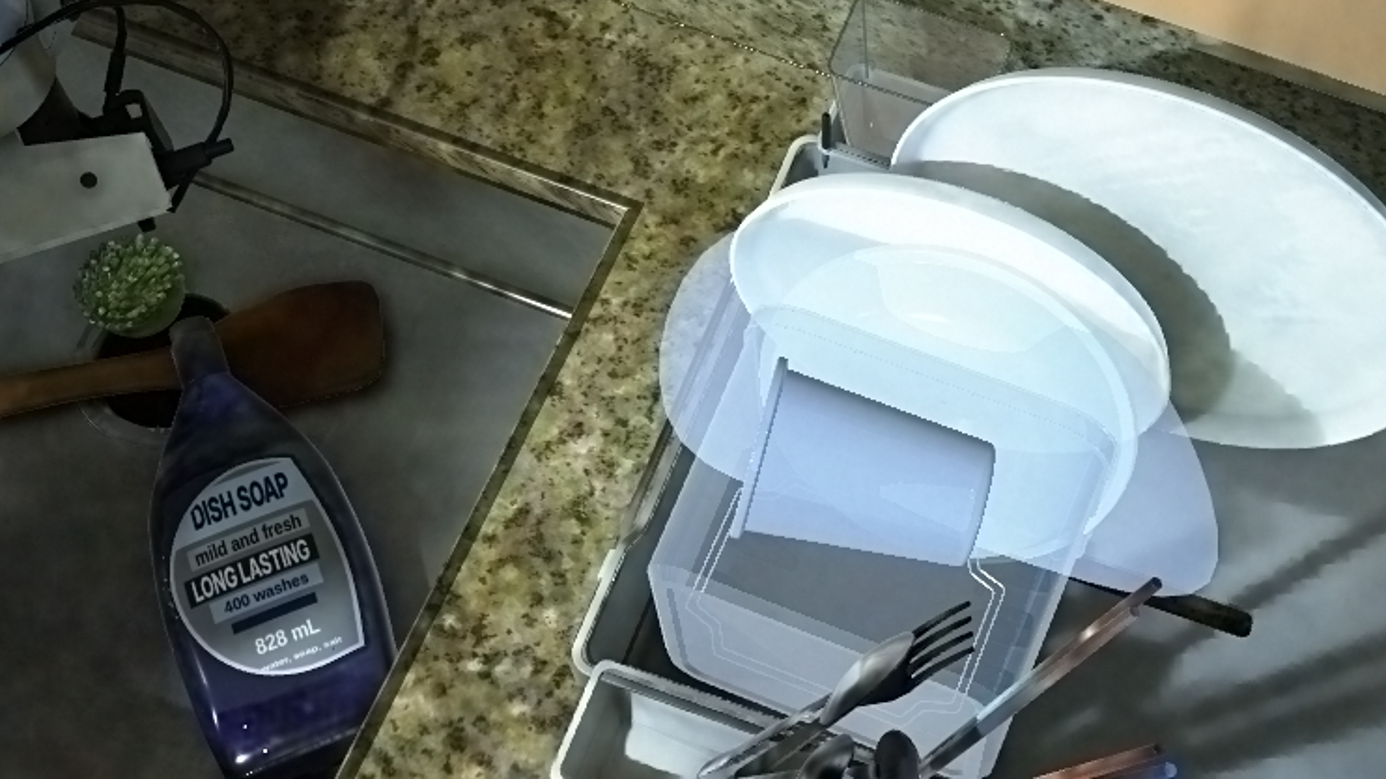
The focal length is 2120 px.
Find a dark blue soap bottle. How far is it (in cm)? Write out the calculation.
Location: (299, 679)
Edges: (155, 578), (354, 511)
Size in pixels = √((354 − 155)² + (578 − 511)²) = 210 px
Actual size ≈ 11.1 cm
Depth = focal length × actual size ÷ size in pixels = 2120 × 11.1 ÷ 210 = 112.1 cm
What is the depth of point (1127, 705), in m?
1.02
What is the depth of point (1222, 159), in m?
0.88
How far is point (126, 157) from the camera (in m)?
1.02
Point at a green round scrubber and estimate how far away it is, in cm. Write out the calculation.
Location: (139, 275)
Edges: (79, 267), (182, 301)
Size in pixels = √((182 − 79)² + (301 − 267)²) = 108 px
Actual size ≈ 6.3 cm
Depth = focal length × actual size ÷ size in pixels = 2120 × 6.3 ÷ 108 = 123.7 cm
